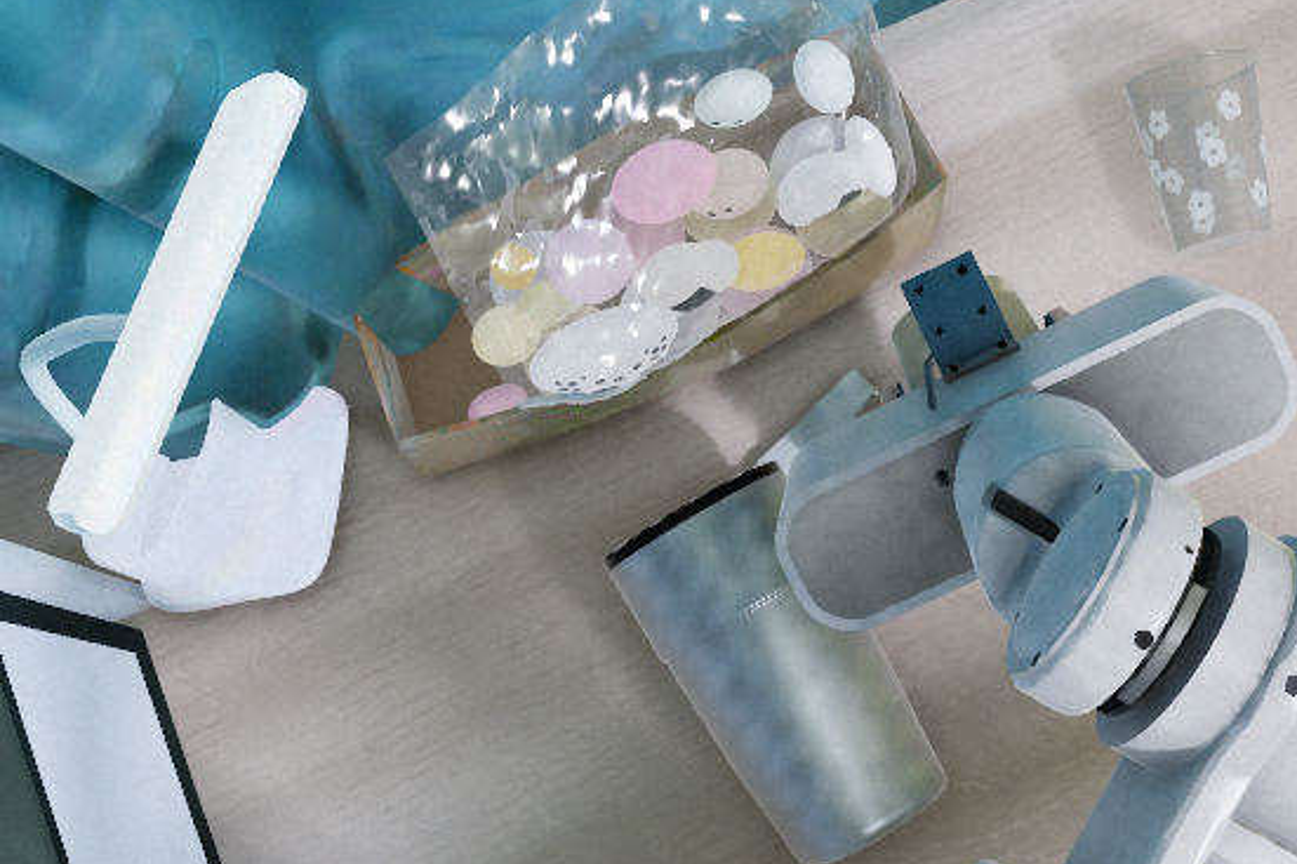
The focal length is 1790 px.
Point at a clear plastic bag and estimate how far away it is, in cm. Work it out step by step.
Position in the image: (777, 81)
Endpoints: (435, 254), (896, 88)
Apparent size = sqrt((896 - 435)^2 + (254 - 88)^2) = 490 px
Real size ≈ 20.8 cm
Distance = focal length * real size / apparent size = 1790 * 20.8 / 490 = 76.0 cm
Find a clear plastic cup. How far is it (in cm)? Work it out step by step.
Position in the image: (1208, 123)
Endpoints: (1186, 56), (1233, 246)
Apparent size = sqrt((1233 - 1186)^2 + (246 - 56)^2) = 196 px
Real size ≈ 8.9 cm
Distance = focal length * real size / apparent size = 1790 * 8.9 / 196 = 81.3 cm
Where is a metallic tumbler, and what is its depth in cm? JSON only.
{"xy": [829, 707], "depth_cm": 72.7}
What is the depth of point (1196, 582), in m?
0.390
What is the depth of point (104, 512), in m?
0.500
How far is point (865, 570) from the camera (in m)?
0.546
